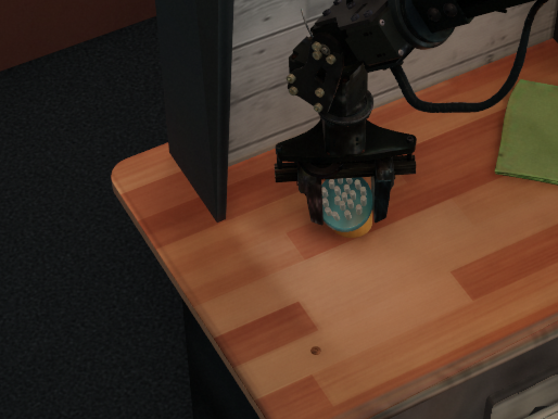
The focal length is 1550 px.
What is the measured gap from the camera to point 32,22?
206.7 centimetres

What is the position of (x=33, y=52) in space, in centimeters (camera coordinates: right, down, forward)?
(-33.1, -21.1, 210.4)

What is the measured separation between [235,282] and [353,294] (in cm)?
8.9

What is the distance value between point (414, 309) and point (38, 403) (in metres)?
0.730

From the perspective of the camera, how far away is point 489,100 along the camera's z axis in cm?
92.3

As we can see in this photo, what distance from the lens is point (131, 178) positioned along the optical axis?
1.224 m

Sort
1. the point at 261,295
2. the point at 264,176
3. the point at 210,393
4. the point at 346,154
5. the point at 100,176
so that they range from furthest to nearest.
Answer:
the point at 100,176 > the point at 210,393 > the point at 264,176 > the point at 261,295 > the point at 346,154

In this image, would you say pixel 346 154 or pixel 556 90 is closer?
pixel 346 154

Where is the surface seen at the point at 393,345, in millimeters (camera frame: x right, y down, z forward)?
(83, 98, 1115)

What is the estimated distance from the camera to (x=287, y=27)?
3.787ft

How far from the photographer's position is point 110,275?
6.133 ft

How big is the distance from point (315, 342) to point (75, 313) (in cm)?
76.3

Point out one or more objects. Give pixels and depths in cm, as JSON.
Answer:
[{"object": "green cloth", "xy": [534, 132], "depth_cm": 124.8}]

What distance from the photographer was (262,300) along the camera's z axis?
1.143m

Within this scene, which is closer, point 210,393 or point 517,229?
point 517,229

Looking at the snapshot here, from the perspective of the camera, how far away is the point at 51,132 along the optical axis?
2.026 meters

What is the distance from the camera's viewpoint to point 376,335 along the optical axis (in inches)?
44.12

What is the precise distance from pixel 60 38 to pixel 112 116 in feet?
0.490
